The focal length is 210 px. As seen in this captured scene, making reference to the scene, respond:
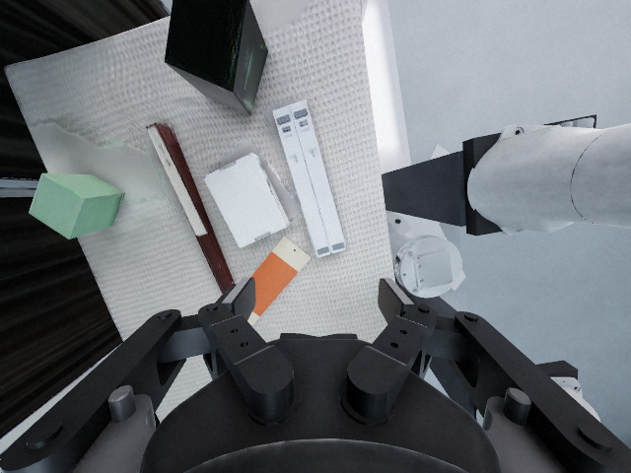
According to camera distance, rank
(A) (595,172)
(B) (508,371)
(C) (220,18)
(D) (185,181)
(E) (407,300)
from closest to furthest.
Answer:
(B) (508,371) < (E) (407,300) < (A) (595,172) < (C) (220,18) < (D) (185,181)

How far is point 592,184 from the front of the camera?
21.9 cm

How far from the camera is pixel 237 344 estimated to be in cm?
7.0

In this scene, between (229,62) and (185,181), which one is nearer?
(229,62)

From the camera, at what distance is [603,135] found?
0.734 feet

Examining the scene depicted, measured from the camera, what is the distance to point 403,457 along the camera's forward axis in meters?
0.025

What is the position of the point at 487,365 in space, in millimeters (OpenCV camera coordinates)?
(61, 45, 74)

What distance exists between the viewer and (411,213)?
61.3cm

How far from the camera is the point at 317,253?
0.401 metres

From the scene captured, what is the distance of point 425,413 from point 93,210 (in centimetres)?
49.7

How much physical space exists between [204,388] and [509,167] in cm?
42.9

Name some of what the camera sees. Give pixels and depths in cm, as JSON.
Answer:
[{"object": "long white slab", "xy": [303, 166], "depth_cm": 36.9}, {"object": "beige orange card", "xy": [271, 271], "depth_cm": 41.9}, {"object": "green block", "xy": [92, 212], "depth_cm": 34.6}, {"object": "white box", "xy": [244, 216], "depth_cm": 36.0}, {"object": "black box", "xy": [227, 68], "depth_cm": 26.0}, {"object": "dark red folding fan", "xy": [181, 182], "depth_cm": 36.7}]

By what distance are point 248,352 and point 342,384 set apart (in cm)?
3.0

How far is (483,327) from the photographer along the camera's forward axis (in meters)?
0.088

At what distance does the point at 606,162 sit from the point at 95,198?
2.146 ft

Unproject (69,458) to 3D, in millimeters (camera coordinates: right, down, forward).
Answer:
(-55, 50, 47)

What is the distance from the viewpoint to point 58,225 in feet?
1.080

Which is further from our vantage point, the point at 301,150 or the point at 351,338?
the point at 301,150
